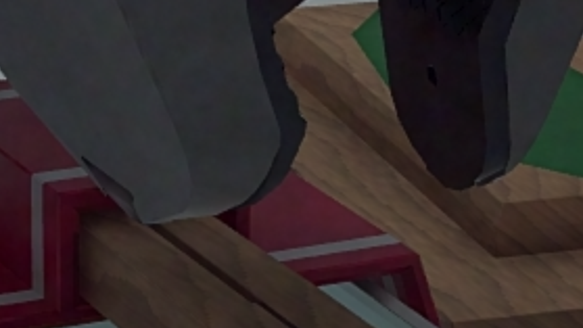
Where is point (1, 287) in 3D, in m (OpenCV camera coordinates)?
(-0.031, 0.013, 0.376)

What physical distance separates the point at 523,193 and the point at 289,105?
21.7cm

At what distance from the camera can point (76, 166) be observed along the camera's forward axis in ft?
1.229

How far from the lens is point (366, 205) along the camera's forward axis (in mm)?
534

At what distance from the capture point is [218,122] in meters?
0.298

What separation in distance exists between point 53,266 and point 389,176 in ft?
0.598

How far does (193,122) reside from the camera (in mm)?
297

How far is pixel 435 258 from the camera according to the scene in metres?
0.512

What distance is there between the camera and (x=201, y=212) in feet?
1.021

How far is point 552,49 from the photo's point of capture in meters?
0.333

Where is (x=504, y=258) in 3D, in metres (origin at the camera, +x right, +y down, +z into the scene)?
(0.031, 0.014, 0.513)

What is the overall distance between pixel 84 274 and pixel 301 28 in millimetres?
229

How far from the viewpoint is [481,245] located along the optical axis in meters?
0.517

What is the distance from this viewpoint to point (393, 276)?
15.42 inches

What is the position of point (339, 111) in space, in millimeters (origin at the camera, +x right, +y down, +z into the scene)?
(8, -8, 574)
